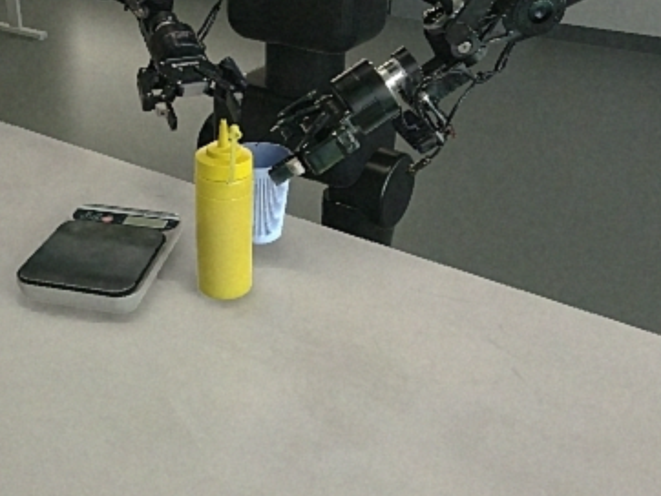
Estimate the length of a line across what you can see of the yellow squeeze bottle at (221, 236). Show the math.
Actual span ≈ 6.1 cm
Edges: (195, 236), (251, 236)
Span in the image = 251 - 195 = 56 px
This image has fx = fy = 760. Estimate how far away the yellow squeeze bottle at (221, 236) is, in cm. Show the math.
Depth = focal length · actual span / span in the image = 760 · 6.1 / 56 = 82.8 cm
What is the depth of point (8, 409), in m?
0.701
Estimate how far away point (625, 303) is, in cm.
215.4
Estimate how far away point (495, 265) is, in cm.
233.8
